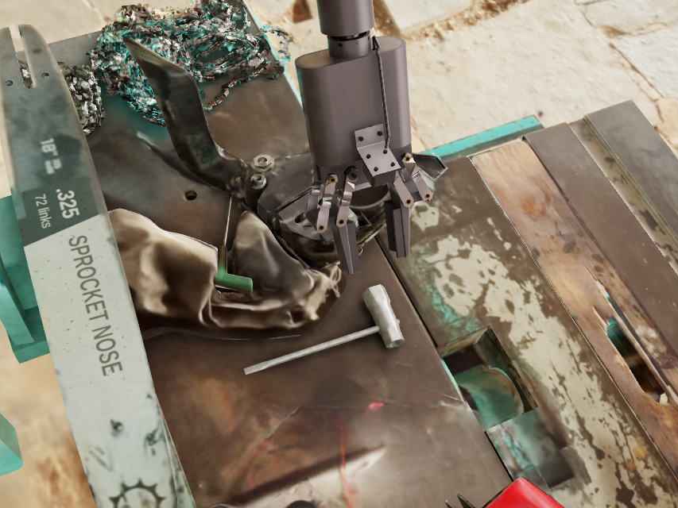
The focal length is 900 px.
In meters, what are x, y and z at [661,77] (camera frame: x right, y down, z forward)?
(0.866, -0.475, 2.419)

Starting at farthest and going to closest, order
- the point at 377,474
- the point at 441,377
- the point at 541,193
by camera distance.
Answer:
the point at 541,193 → the point at 441,377 → the point at 377,474

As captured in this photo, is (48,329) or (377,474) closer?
(48,329)

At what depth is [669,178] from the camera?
3.384 feet

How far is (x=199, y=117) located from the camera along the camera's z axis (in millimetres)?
903

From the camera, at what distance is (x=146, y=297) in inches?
33.58

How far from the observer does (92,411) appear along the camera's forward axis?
69.7 cm

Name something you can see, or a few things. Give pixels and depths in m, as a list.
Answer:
- grey chainsaw guide bar (119, 377): 0.713 m

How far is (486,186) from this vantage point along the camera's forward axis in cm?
100.8

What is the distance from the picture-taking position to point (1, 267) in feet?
2.647

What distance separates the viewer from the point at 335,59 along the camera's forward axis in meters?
0.760

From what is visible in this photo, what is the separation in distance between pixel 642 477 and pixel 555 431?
8.8cm

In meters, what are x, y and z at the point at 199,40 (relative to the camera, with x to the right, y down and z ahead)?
(-0.165, -0.254, 1.066)

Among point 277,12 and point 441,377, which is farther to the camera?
point 277,12

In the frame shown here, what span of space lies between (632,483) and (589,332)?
0.158 metres

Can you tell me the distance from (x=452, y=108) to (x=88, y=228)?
5.370ft

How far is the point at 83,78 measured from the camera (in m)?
1.042

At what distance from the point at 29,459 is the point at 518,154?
3.855 feet
